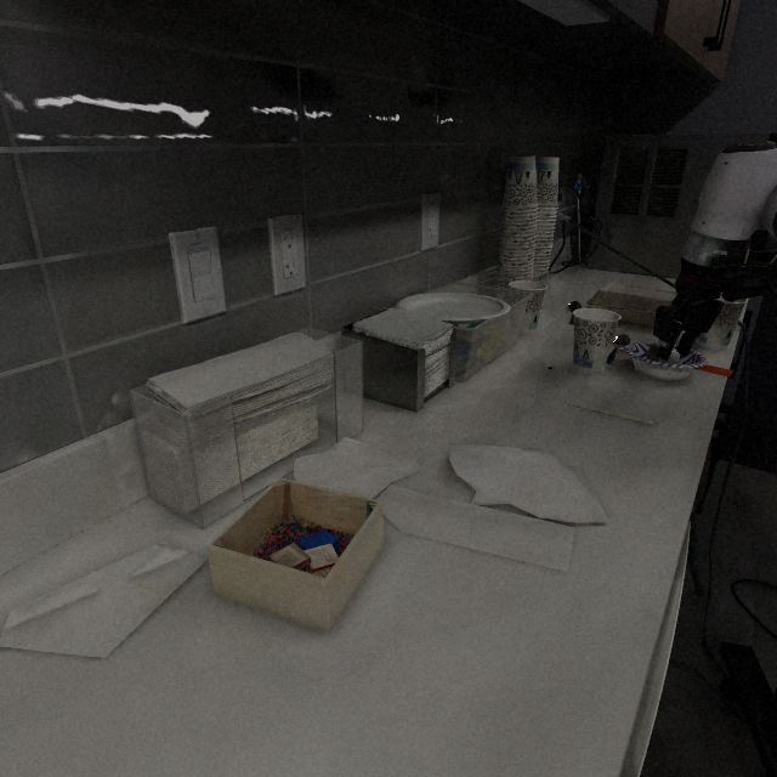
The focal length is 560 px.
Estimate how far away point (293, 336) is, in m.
0.803
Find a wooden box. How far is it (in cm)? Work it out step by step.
Pixel: (233, 572)
Opposite edges: (228, 525), (367, 571)
Apparent size = √((367 - 228)² + (571 - 525)²) = 146 px
Physical size ≈ 15.1 cm
Distance = focal length · physical size / apparent size = 560 · 15.1 / 146 = 57.9 cm
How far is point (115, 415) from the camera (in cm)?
67.8
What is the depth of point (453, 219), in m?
1.282
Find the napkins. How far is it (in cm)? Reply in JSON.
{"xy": [385, 325], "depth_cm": 96.3}
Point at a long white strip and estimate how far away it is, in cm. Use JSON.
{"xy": [438, 519], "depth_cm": 68.0}
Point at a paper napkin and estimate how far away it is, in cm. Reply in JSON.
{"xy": [128, 582], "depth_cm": 57.8}
